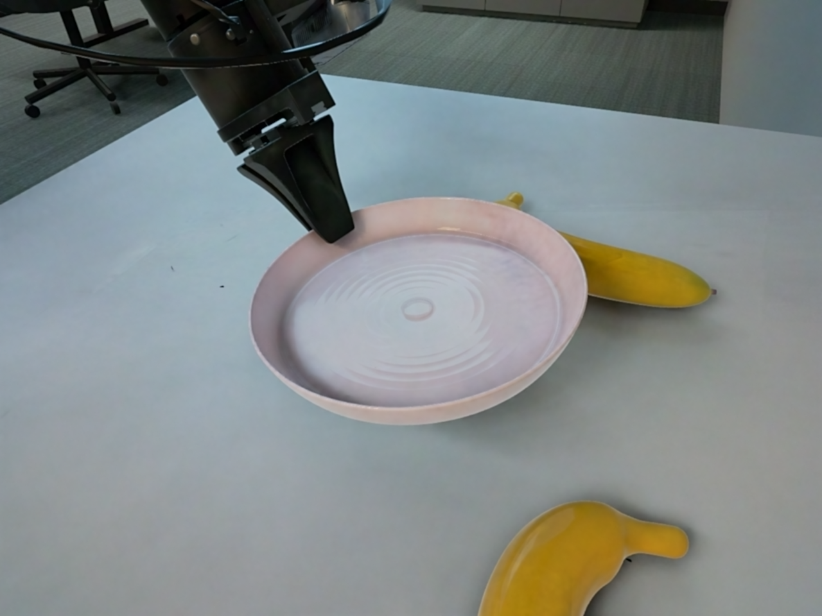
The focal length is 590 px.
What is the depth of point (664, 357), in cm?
37.9
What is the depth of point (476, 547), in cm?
28.5
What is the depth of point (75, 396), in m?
0.364
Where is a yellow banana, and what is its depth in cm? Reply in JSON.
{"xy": [564, 580], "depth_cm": 23.6}
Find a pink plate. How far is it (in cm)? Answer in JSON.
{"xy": [433, 271], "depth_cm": 36.4}
